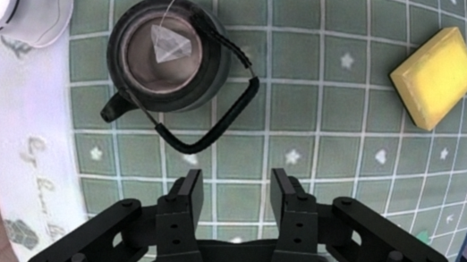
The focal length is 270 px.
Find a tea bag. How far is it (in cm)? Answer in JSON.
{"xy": [179, 43], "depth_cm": 18.6}
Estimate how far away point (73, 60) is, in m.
0.23
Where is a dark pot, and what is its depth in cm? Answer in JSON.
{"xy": [159, 88], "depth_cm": 19.2}
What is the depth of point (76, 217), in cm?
27.2
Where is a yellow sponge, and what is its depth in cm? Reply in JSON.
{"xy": [429, 69], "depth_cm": 20.7}
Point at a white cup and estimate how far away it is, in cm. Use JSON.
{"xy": [41, 14], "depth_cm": 18.4}
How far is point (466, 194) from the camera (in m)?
0.27
